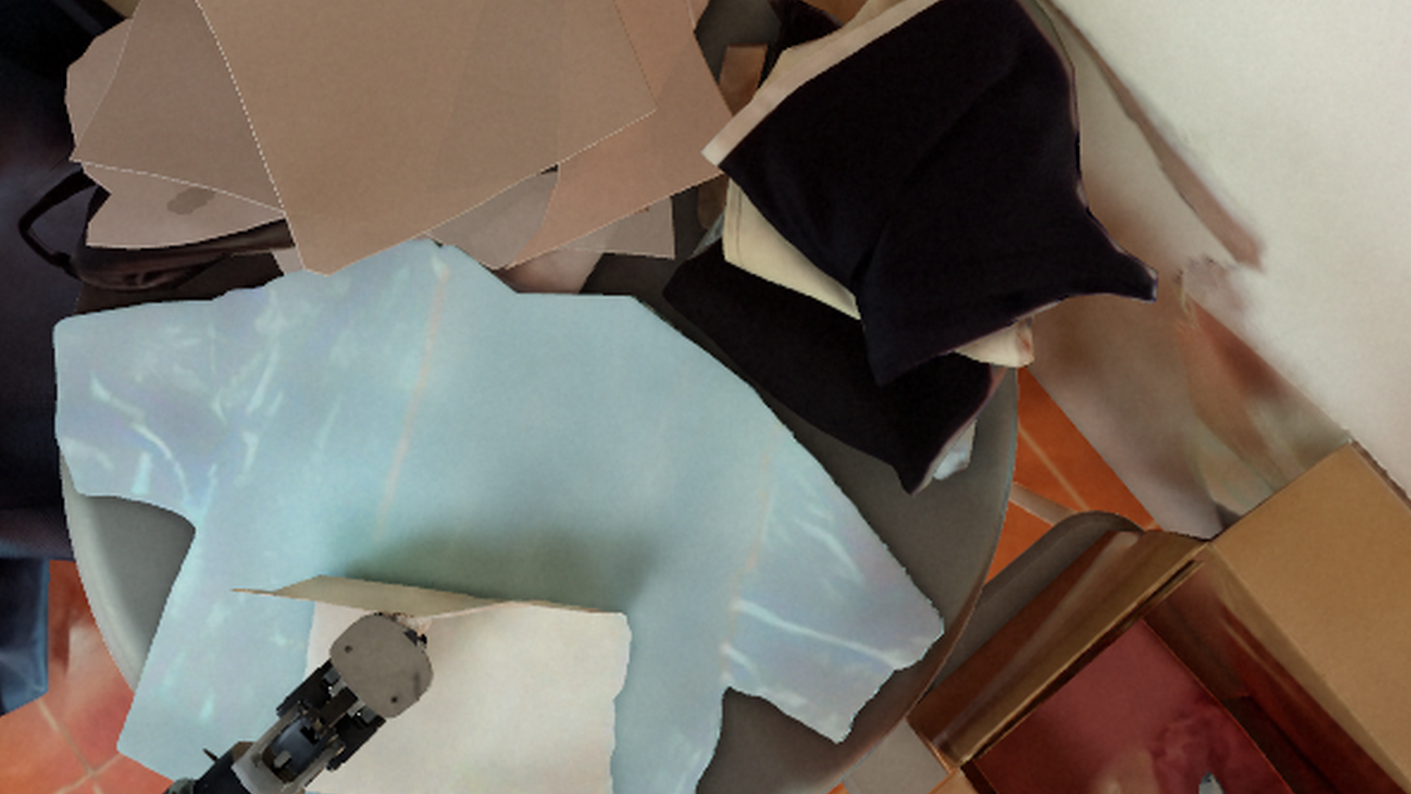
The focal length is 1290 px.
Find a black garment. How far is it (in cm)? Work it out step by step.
Pixel: (937, 191)
Edges: (872, 40), (991, 333)
Span in the image = √((991 - 872)² + (333 - 40)²) = 316 px
Real span ≈ 20.0 cm
Distance from the camera = focal length · real span / span in the image = 1290 · 20.0 / 316 = 81.6 cm
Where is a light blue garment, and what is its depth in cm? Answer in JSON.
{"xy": [666, 530], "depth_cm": 91.5}
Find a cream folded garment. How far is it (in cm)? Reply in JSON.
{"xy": [756, 253], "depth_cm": 85.5}
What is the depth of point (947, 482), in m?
0.92
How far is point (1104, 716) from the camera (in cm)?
107.3
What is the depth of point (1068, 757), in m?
1.07
